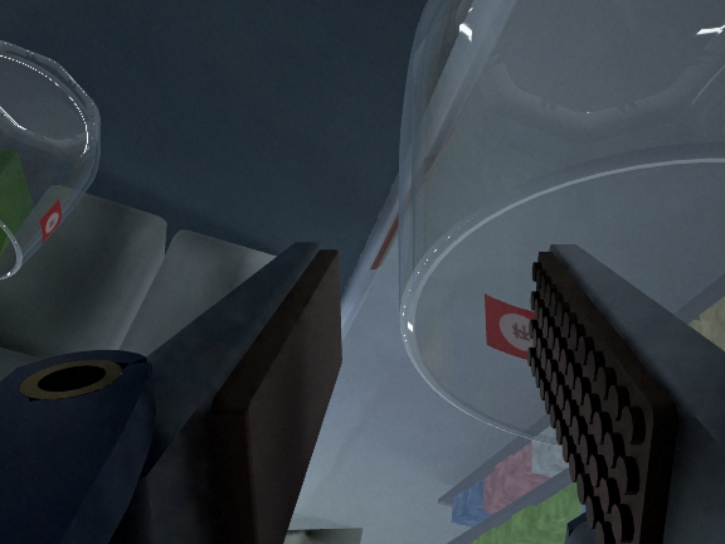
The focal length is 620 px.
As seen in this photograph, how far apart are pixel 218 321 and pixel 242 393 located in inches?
0.63

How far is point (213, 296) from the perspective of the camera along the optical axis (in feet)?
1.216

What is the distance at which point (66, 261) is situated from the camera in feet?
1.165

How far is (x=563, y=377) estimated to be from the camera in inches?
3.09

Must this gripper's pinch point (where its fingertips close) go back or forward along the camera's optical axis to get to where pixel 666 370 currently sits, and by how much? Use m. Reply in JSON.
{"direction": "back", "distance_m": 0.050}

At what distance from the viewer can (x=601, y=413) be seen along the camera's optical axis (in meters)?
0.059

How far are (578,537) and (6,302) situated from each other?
319mm

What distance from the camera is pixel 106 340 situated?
0.338m

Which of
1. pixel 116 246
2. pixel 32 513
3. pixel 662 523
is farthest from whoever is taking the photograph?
pixel 116 246

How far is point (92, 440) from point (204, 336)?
27 mm

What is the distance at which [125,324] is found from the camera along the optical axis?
362 mm

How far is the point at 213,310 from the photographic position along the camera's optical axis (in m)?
0.070

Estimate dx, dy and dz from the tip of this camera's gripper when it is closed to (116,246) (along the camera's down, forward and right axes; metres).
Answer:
(-0.021, 0.268, -0.152)

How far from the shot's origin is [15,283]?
0.339m

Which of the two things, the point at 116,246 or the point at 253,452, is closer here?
the point at 253,452

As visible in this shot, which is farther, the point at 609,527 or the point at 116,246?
the point at 116,246

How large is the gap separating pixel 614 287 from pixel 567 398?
0.015m

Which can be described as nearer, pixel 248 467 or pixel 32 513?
pixel 32 513

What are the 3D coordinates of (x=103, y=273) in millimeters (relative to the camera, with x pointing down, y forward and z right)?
(1, 358, -143)

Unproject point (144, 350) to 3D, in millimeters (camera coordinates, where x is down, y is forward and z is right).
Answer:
(42, 342, -116)

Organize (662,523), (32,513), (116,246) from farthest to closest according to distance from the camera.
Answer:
(116,246), (662,523), (32,513)

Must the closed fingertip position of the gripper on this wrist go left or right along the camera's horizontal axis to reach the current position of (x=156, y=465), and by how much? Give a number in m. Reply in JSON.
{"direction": "left", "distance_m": 0.025}

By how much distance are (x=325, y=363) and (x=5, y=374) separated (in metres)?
0.279

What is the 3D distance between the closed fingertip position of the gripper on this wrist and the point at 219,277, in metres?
0.295

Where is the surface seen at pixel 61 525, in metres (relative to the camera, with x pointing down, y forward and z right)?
(0.011, 0.028, -0.013)

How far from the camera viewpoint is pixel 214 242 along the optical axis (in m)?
0.394

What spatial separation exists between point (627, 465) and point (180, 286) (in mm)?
343
